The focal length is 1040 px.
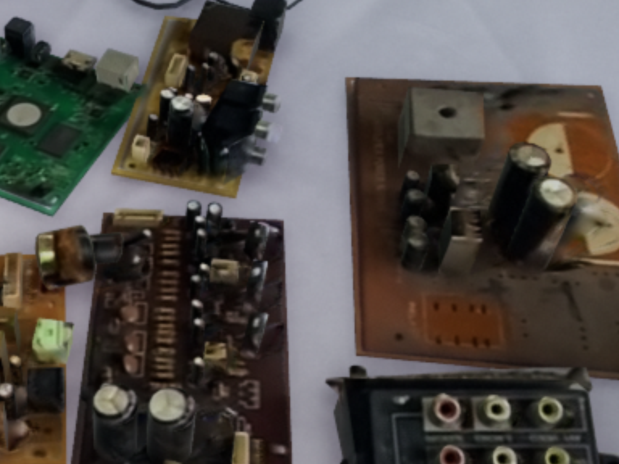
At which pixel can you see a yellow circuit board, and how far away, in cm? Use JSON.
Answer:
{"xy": [191, 134], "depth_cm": 45.5}

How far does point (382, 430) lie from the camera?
358mm

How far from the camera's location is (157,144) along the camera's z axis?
0.457 m

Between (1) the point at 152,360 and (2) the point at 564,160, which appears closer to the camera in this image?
(1) the point at 152,360

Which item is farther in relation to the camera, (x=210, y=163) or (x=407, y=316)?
(x=210, y=163)

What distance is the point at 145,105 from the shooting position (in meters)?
0.472

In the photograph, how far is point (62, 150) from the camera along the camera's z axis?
17.73 inches

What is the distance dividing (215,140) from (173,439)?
0.457 ft

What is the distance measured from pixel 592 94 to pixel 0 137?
0.274 meters

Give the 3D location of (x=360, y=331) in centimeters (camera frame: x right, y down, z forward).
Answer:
(1.8, 3.8, 40.9)

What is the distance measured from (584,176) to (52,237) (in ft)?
0.762

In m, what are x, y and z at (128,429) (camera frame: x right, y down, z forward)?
(-0.060, 0.066, 0.343)

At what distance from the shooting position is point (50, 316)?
1.288ft

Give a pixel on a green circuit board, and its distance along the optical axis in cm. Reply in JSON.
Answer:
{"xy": [4, 118], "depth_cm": 45.9}

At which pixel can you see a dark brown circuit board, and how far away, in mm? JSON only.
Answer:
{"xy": [165, 343], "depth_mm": 392}

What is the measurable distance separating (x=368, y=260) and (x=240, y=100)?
87 millimetres

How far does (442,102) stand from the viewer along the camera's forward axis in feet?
1.523

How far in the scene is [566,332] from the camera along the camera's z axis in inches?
16.56

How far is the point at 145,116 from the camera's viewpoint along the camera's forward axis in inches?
18.40

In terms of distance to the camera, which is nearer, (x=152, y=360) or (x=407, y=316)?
(x=152, y=360)

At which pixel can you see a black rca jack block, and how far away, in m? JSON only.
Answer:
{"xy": [469, 458], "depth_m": 0.356}
